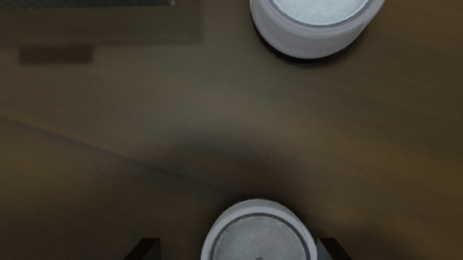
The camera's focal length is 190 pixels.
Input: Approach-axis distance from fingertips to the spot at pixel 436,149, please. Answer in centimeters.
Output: Only counting the approach direction, the spot at pixel 436,149 is forward of the fingertip plane by 1.9 cm.
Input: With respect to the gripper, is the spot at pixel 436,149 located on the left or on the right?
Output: To reach the spot at pixel 436,149, the hand has to go right.
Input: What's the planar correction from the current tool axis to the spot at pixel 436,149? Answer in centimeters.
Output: Aligning the claw with the spot at pixel 436,149 in the gripper frame takes 12.0 cm to the right and 5.1 cm up.
